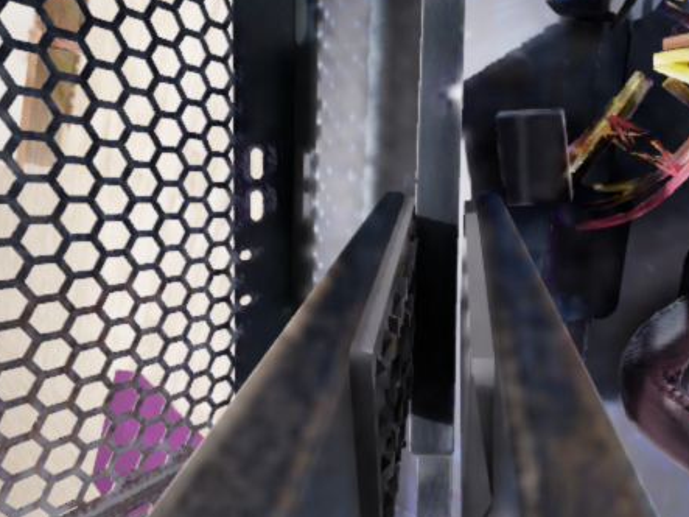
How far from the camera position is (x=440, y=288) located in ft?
0.24

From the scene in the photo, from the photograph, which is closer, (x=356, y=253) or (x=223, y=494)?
(x=223, y=494)

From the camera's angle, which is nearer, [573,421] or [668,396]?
[573,421]

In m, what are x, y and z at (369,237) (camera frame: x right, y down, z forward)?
(0.004, -0.003, 0.064)

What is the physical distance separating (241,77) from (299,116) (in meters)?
0.03

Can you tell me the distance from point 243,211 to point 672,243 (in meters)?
0.14

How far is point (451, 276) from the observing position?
0.07 meters

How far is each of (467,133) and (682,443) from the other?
0.11 m

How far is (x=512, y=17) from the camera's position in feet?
0.45

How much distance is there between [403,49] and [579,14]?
6.0cm

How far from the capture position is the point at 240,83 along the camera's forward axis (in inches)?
6.85

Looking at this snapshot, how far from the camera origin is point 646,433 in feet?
0.33

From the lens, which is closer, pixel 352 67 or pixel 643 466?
pixel 643 466

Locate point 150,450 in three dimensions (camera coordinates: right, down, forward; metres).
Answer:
(-0.060, 0.062, 0.166)

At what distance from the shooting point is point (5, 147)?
0.419ft

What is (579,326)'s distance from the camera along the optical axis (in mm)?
139

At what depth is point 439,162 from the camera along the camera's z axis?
0.07 m
